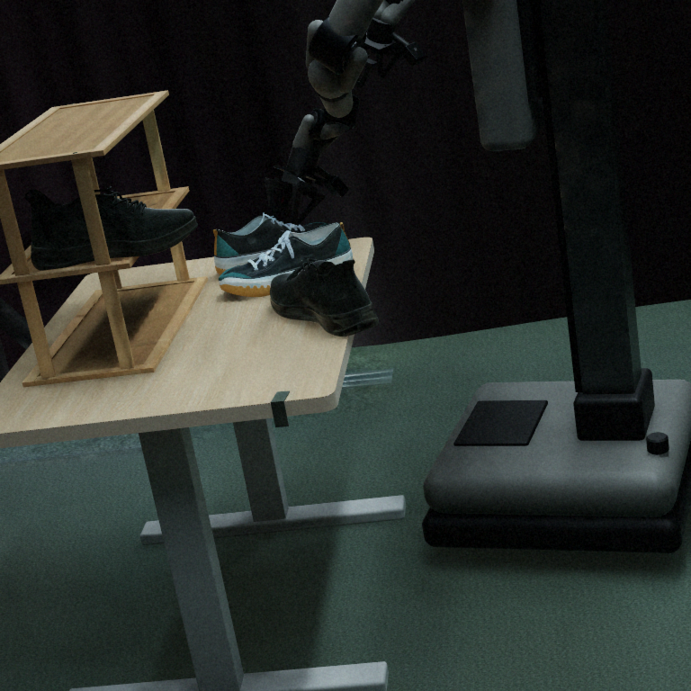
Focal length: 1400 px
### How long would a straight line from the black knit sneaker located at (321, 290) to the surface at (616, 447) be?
Somewhere around 0.7 metres.

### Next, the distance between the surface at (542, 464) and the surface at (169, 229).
My estimate is 0.8 metres.

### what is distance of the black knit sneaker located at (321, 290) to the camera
2.3 metres.

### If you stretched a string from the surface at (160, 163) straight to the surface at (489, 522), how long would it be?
I'd say 0.9 metres.

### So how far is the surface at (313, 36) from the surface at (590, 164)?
About 0.5 metres apart.

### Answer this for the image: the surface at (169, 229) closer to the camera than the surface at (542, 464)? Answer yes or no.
Yes

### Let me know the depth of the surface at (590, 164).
2.5 metres, roughly.

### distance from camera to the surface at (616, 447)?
I'd say 2.6 metres.

